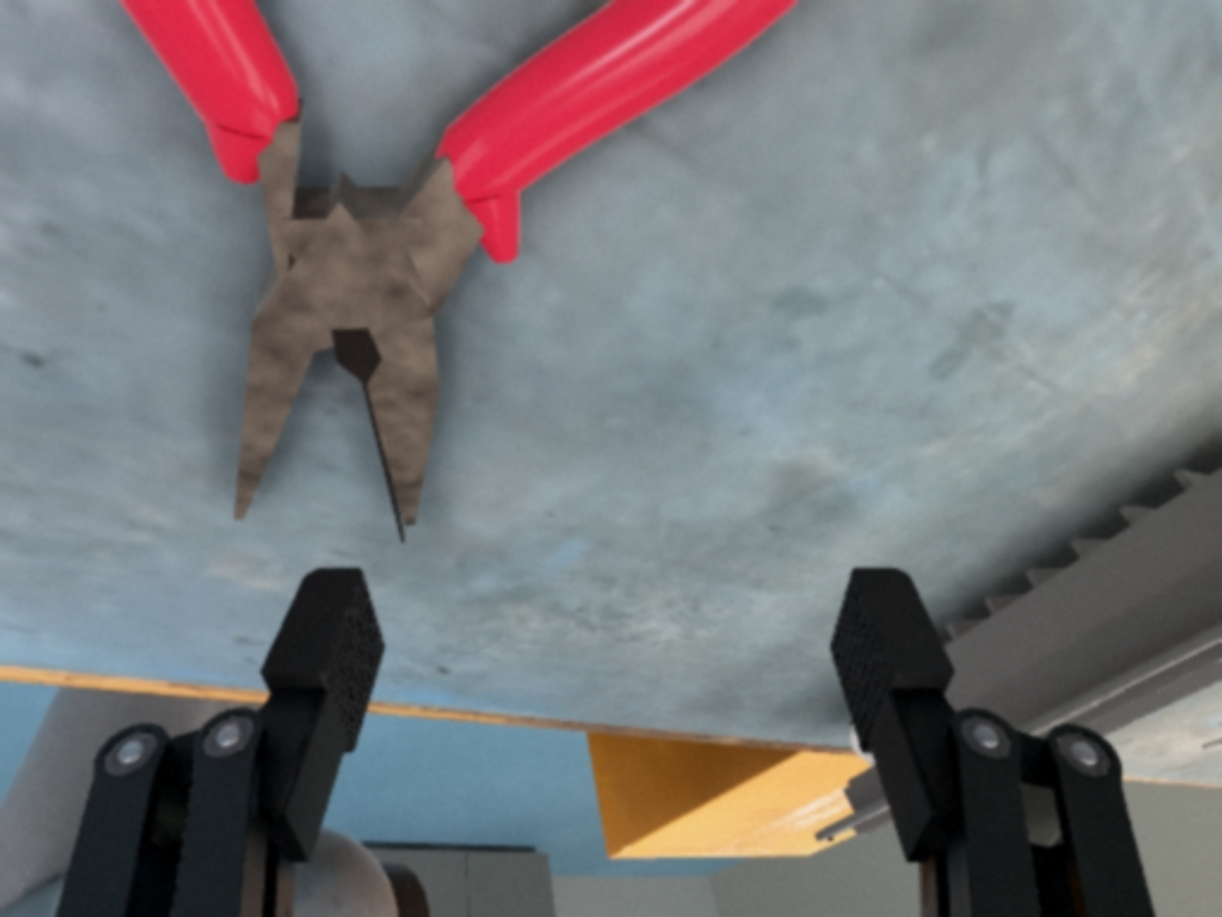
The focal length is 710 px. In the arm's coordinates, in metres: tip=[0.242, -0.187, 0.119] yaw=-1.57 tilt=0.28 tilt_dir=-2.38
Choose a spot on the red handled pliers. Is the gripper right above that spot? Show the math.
Red handled pliers: at (323, 282)
Where the gripper would land: (563, 407)
Offset right in the image ≈ -0.033 m
Offset up in the image ≈ 0.038 m
Image right, in the arm's axes = (cos(yaw), sin(yaw)) = (cos(-1.57), sin(-1.57)) = (0.001, -1.000)
Image up, in the arm's axes = (-sin(yaw), cos(yaw)) = (1.000, 0.001)
Move = offset right × image right + offset up × image up = -0.033 × (0.001, -1.000) + 0.038 × (1.000, 0.001) = (0.038, 0.033) m
New position = tip + move = (0.242, -0.187) + (0.038, 0.033) = (0.280, -0.154) m
Length of the move = √(0.038² + 0.033²) = 0.050 m
Lined up (within 0.02 m)? 0.050 ≥ 0.02, so no
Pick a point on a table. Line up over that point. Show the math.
Table: at (406, 712)
Where the gripper would land: (563, 407)
Offset right in the image ≈ -0.055 m
Offset up in the image ≈ -0.125 m
Image right, in the arm's axes = (cos(yaw), sin(yaw)) = (cos(-1.57), sin(-1.57)) = (0.001, -1.000)
Image up, in the arm's axes = (-sin(yaw), cos(yaw)) = (1.000, 0.001)
Move = offset right × image right + offset up × image up = -0.055 × (0.001, -1.000) + (-0.125) × (1.000, 0.001) = (-0.125, 0.055) m
New position = tip + move = (0.242, -0.187) + (-0.125, 0.055) = (0.117, -0.132) m
Length of the move = √((-0.125)² + 0.055²) = 0.137 m
Lined up to begin with (within 0.02 m)? 0.137 ≥ 0.02, so no
